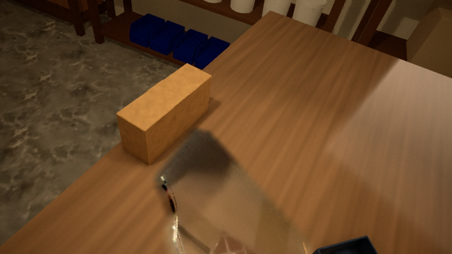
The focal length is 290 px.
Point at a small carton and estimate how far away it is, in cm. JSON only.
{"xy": [158, 114], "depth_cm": 47.7}
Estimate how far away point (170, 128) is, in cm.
52.4
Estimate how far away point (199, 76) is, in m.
0.562
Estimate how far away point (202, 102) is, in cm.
59.2
